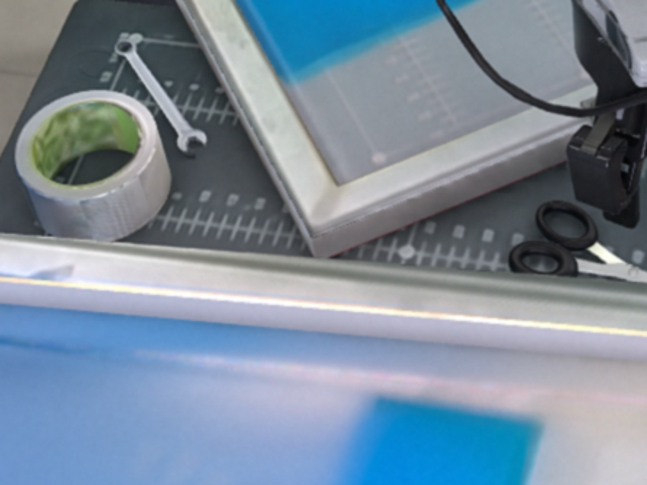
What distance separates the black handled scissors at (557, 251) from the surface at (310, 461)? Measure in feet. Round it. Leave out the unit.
1
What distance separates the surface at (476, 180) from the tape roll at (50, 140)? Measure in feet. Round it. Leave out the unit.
1
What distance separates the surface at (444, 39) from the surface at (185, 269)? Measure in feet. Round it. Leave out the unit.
1
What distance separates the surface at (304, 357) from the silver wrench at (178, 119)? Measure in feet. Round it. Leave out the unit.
1
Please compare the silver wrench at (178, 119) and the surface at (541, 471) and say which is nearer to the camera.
surface at (541, 471)
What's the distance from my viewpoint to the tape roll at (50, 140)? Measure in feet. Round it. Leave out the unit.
5
